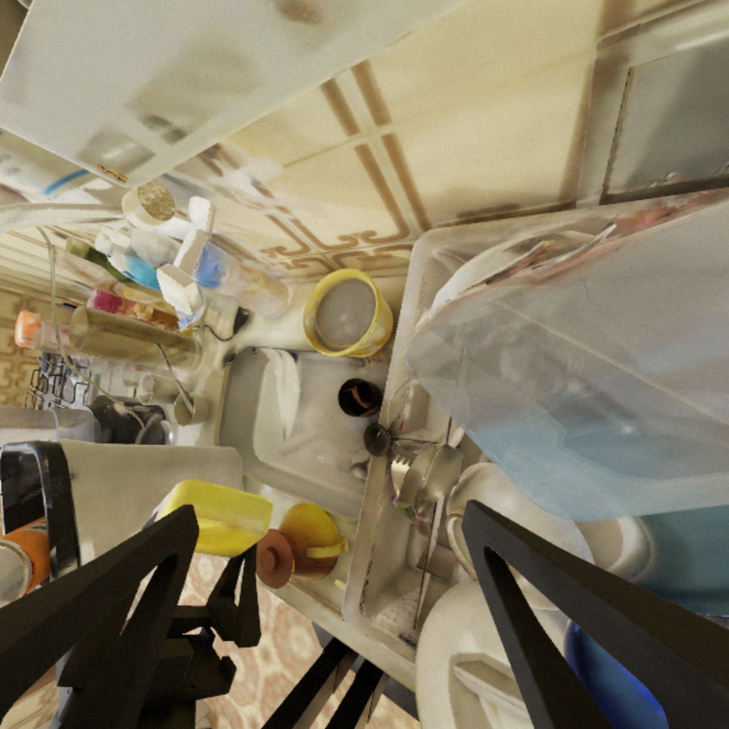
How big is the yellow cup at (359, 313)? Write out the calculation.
True size ≈ 12.6 cm
Edge pixels: (303, 313), (392, 313)
Apparent size = 392 − 303 = 89 px
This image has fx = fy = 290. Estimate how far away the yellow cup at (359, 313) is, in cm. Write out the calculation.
Depth = focal length × true size / apparent size = 290 × 12.6 / 89 = 41.1 cm
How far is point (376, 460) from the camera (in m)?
0.312
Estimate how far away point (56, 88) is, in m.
0.115
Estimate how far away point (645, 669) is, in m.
0.047
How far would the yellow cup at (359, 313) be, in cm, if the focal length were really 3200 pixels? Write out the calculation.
Depth = focal length × true size / apparent size = 3200 × 12.6 / 89 = 453.0 cm
